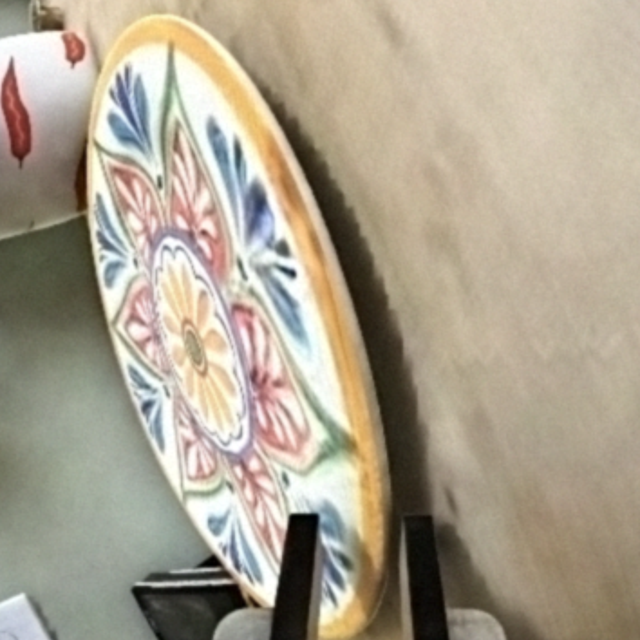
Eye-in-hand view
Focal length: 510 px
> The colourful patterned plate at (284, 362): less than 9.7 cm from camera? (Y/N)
N
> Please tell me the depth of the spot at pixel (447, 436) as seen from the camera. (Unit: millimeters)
about 110 mm
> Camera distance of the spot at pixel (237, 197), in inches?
about 5.0 in
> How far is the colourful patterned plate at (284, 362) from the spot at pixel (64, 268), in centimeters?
about 31.5 cm
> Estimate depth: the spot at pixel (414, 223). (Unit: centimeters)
about 10.1 cm
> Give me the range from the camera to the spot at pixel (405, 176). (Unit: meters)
about 0.099 m
